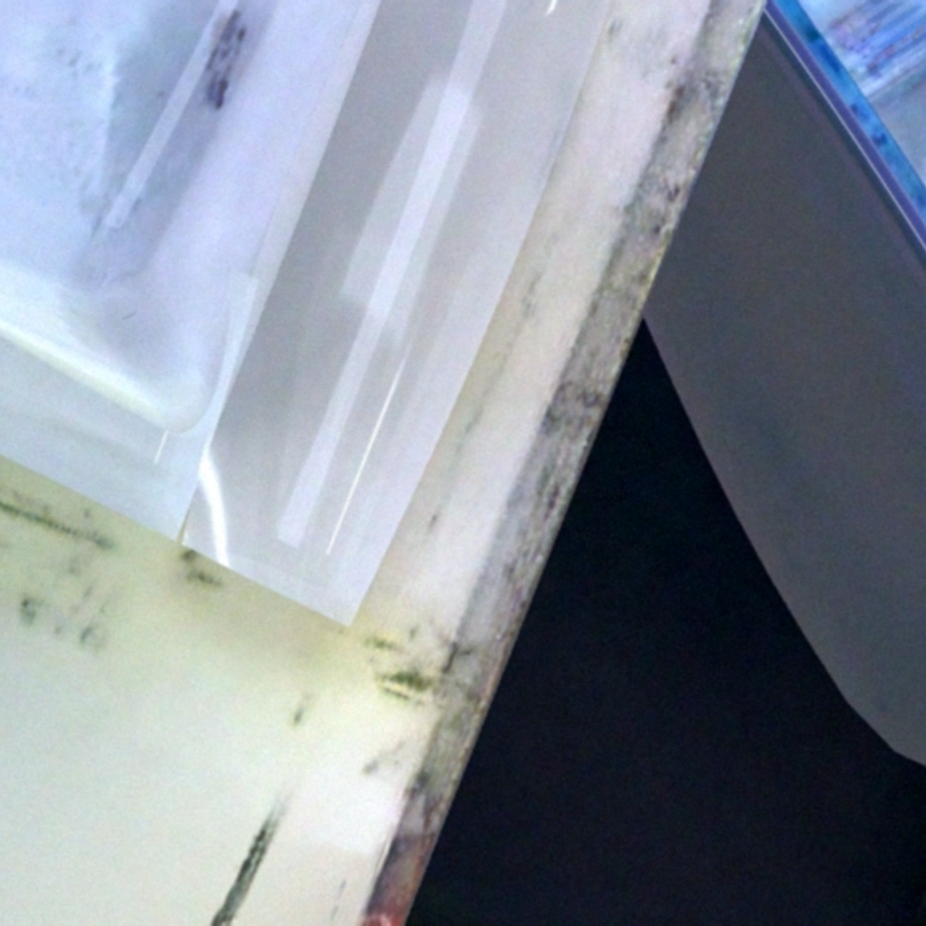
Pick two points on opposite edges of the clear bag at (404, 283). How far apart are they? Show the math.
True span ≈ 6.8 cm
Endpoints: (268, 229), (491, 318)
Apparent span = √((491 − 268)² + (318 − 229)²) = 240 px
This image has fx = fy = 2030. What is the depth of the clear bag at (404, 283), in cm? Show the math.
Distance = focal length × true span ÷ apparent span = 2030 × 6.8 ÷ 240 = 57.5 cm
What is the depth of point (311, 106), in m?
0.58
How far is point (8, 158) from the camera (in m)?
0.47
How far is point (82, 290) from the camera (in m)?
0.47
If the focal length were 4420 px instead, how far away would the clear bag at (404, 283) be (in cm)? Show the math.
Distance = focal length × true span ÷ apparent span = 4420 × 6.8 ÷ 240 = 125.2 cm
